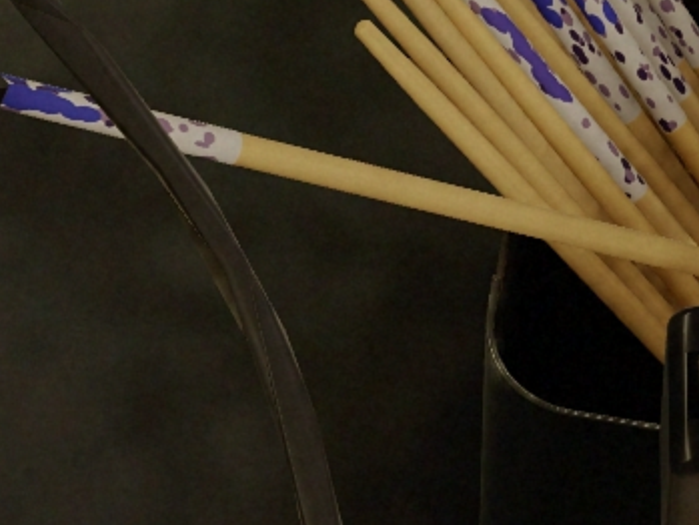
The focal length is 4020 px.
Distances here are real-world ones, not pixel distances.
Distance (the spot at (349, 275), the spot at (621, 341)): 0.07 meters.
the spot at (535, 515) compared to the spot at (75, 49), nearer: The spot at (75, 49).
depth reading for the spot at (283, 337): 0.58 meters.
